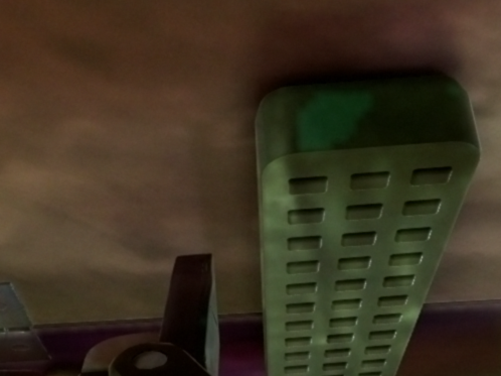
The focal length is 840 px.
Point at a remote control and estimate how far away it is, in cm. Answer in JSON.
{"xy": [366, 274], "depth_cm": 21.9}
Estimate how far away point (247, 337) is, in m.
0.310
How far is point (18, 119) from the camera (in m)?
0.182
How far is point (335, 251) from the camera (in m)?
0.206
